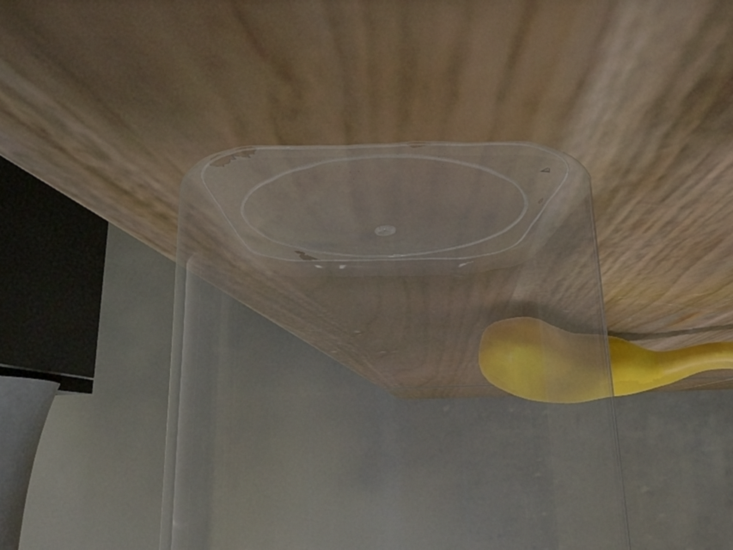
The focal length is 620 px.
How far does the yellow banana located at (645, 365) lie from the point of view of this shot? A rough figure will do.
About 0.33m

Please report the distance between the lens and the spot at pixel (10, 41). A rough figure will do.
About 0.09m

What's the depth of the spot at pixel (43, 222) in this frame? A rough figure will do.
About 0.49m

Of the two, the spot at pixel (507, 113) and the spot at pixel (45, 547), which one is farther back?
The spot at pixel (45, 547)

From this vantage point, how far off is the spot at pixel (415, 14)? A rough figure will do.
About 0.08m

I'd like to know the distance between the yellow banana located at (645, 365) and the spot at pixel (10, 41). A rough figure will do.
About 0.33m

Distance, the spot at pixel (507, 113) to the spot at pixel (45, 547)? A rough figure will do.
About 1.06m

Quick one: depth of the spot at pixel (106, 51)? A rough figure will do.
About 0.09m

